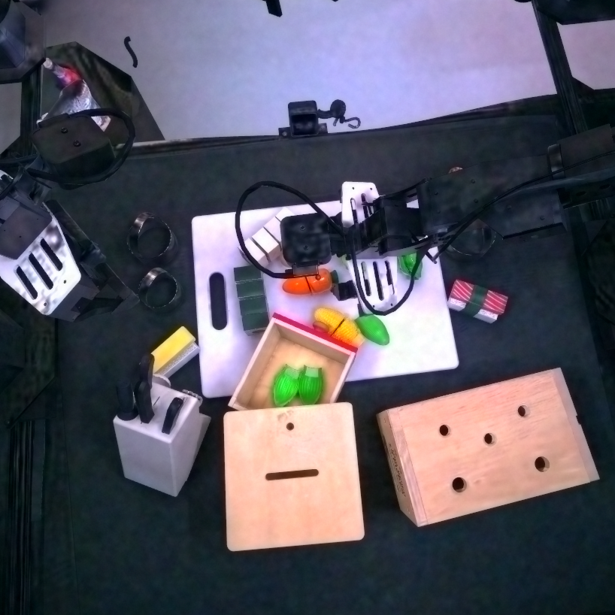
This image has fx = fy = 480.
How far away does the point at <462, 409> sit from the point where this was shot?

About 21.0 in.

does the knife block at pixel <143, 444> sit closer to the lens than the small metal container at pixel <169, 308> does
Yes or no?

Yes.

Check whether the point at <429, 129> lies at a greater depth than the point at <243, 374>. Yes or no?

Yes.

please estimate depth for the wooden drawer box at pixel <286, 491>

About 21.1 in.

